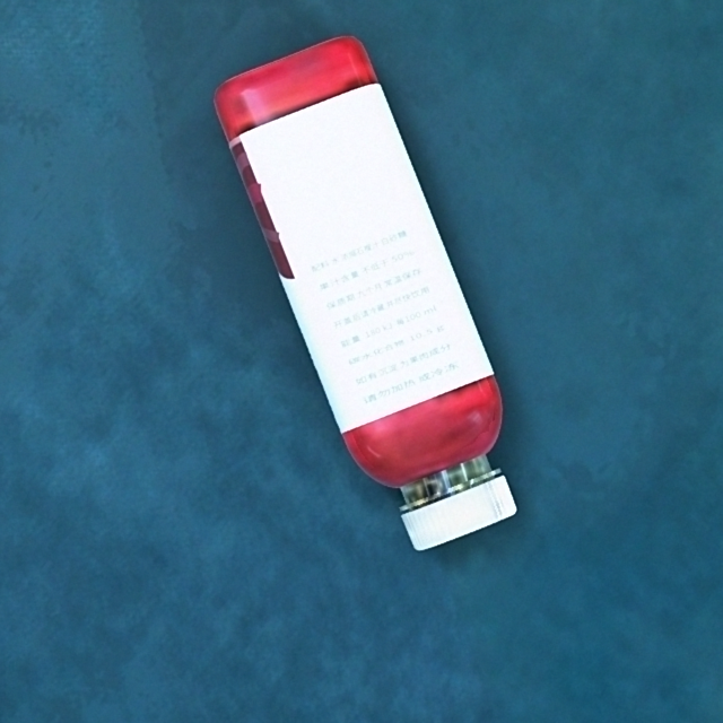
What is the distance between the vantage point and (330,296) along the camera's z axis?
3.055 feet

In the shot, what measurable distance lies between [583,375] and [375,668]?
0.133m

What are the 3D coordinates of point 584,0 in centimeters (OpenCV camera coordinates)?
(8.4, -13.6, 99.5)

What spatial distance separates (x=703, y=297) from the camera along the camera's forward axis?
0.989m

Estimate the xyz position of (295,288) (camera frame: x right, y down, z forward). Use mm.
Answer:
(-23, -26, 935)

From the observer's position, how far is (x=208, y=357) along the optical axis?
0.989m

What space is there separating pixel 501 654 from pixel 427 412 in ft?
0.359

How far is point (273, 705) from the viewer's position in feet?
3.223

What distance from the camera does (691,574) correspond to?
3.229 ft

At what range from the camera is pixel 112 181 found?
99.3 centimetres

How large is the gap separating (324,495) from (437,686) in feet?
0.270

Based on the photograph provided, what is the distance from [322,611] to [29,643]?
10.9cm

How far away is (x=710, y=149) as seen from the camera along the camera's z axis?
992mm

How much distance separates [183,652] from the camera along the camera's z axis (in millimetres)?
984
